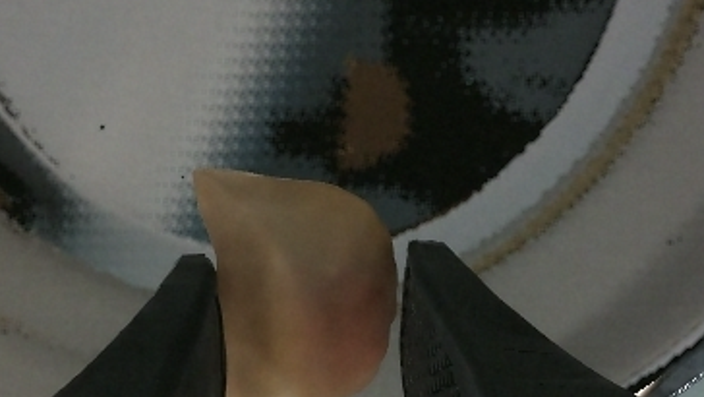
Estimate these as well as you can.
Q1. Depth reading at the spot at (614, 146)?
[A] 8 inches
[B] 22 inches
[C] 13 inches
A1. A

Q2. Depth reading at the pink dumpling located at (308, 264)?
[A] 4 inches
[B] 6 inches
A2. A

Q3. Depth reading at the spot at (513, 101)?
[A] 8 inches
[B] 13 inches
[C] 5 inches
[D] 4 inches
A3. A

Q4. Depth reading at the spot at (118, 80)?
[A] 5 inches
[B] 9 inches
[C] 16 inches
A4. B

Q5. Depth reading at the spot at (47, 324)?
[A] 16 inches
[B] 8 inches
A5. B

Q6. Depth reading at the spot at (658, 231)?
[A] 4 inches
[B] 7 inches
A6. B

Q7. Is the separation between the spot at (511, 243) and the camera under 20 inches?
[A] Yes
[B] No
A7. A

